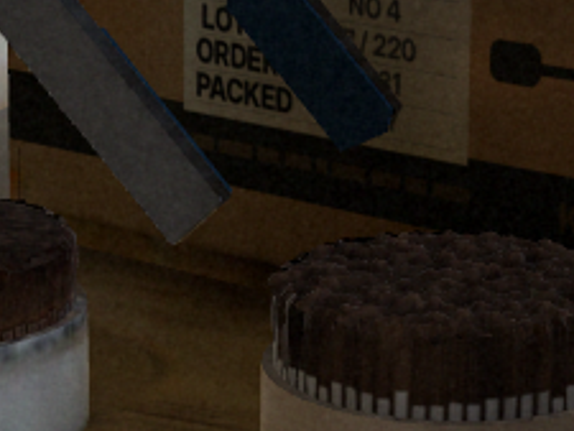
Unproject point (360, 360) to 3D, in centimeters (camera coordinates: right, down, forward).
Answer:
(1.8, 3.6, 70.8)

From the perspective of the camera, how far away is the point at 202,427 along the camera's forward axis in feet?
2.632

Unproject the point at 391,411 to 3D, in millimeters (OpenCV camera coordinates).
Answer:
(26, 48, 708)

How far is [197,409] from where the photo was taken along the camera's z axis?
0.816m

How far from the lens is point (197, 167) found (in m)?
0.703

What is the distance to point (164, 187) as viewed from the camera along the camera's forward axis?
0.707m

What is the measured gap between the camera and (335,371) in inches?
28.10

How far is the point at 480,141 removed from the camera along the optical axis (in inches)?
33.00

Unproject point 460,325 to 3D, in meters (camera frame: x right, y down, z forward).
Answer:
(0.042, 0.027, 0.705)

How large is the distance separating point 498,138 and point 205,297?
0.131 metres

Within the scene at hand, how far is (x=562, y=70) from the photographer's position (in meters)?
0.814

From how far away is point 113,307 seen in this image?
35.77 inches

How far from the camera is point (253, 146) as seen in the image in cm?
90.0
